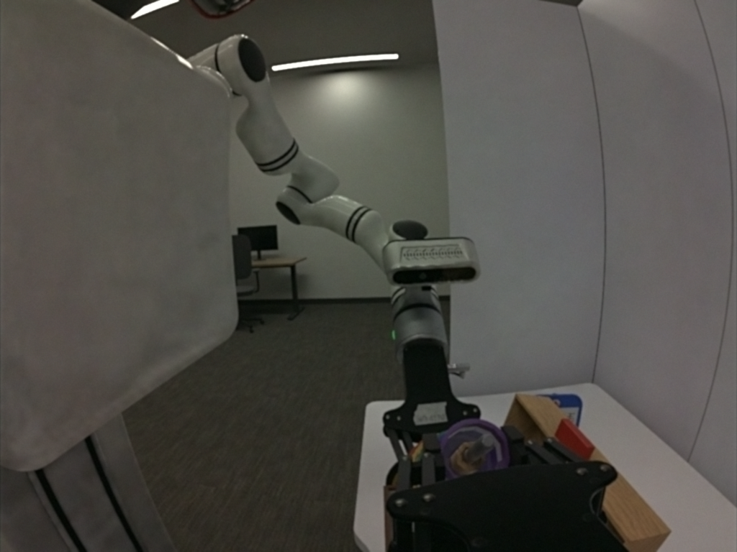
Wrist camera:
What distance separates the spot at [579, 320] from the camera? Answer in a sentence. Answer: In this image, the depth of the spot at [579, 320] is roughly 813 mm.
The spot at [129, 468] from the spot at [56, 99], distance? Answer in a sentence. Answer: The distance from the spot at [129, 468] to the spot at [56, 99] is 418 mm.
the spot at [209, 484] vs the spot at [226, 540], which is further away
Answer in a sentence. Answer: Of the spot at [209, 484] and the spot at [226, 540], the more remote from the camera is the spot at [209, 484].
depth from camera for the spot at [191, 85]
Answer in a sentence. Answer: The distance between the lens and the spot at [191, 85] is 224 mm.
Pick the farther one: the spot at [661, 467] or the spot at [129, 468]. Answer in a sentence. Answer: Of the spot at [661, 467] and the spot at [129, 468], the camera is farther from the spot at [661, 467].
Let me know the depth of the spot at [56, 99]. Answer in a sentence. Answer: The camera is separated from the spot at [56, 99] by 108 mm.
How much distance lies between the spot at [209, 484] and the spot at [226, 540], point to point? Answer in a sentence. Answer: A straight line from the spot at [209, 484] to the spot at [226, 540] would be 397 mm long.
